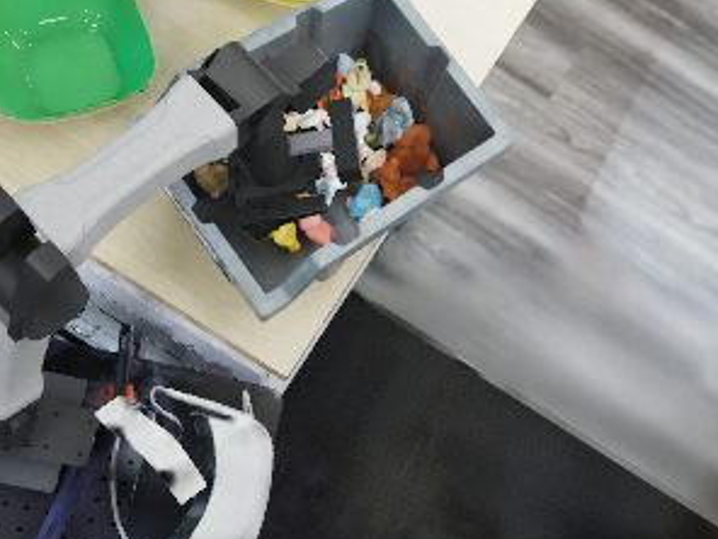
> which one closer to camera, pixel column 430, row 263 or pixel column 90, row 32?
Pixel column 90, row 32 is closer to the camera.
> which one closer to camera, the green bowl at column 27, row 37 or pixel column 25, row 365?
Pixel column 25, row 365 is closer to the camera.
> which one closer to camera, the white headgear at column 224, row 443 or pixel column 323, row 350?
The white headgear at column 224, row 443 is closer to the camera.
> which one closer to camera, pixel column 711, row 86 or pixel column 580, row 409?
Pixel column 580, row 409 is closer to the camera.
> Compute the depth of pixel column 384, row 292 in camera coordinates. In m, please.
Roughly 2.03 m.
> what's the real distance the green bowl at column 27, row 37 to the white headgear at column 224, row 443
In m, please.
Around 0.57 m.
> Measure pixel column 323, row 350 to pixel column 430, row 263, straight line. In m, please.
About 0.33 m apart.
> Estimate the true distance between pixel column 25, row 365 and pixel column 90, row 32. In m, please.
0.48 m
